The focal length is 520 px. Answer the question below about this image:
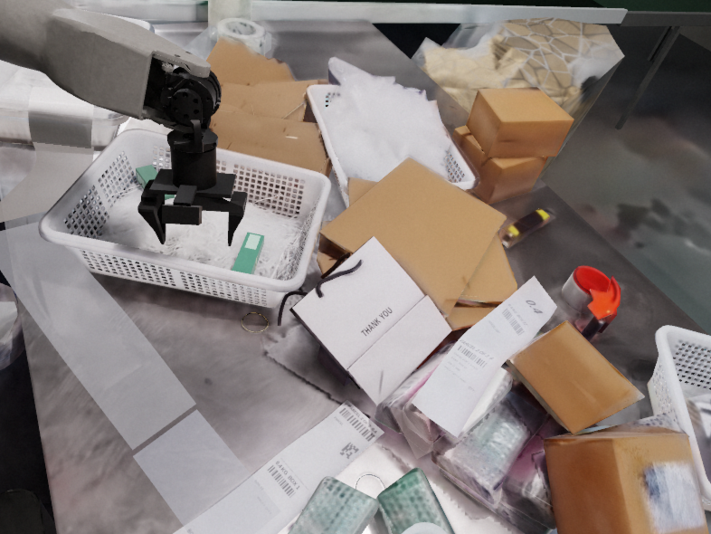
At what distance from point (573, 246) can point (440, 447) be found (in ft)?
2.231

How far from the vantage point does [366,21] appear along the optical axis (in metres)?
1.874

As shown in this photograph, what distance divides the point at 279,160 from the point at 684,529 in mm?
898

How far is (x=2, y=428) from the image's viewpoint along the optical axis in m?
1.033

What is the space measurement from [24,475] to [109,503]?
2.224 feet

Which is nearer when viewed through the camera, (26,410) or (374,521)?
(374,521)

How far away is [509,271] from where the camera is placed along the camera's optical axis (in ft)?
3.033

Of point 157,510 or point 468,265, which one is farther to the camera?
point 468,265

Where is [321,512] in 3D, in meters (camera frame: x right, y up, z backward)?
(-0.037, -0.300, -0.666)

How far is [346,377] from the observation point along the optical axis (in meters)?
0.829

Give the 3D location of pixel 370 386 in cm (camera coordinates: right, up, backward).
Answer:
(2.7, -17.5, -78.9)

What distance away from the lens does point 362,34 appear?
5.852 feet

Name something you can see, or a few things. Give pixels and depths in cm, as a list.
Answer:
- pale grey strip (137, 404): 77.4 cm
- brown carton (606, 519): 61.1 cm

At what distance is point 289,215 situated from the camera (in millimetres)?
1072

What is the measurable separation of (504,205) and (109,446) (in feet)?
3.120

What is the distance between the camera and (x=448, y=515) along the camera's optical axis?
0.739 m

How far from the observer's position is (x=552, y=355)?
742mm

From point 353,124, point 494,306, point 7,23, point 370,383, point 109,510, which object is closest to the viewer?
point 7,23
